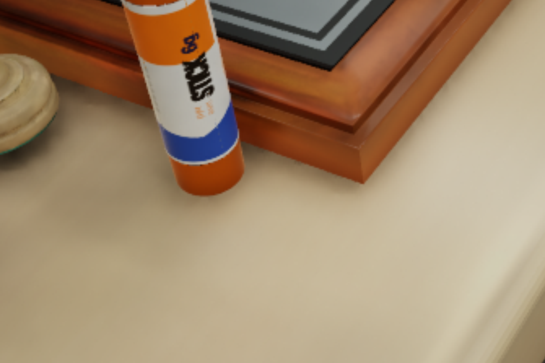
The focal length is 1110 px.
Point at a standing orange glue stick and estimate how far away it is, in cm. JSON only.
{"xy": [171, 78], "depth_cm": 26.6}
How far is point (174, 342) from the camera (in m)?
0.263
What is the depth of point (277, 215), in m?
0.289
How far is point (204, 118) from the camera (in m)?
0.276
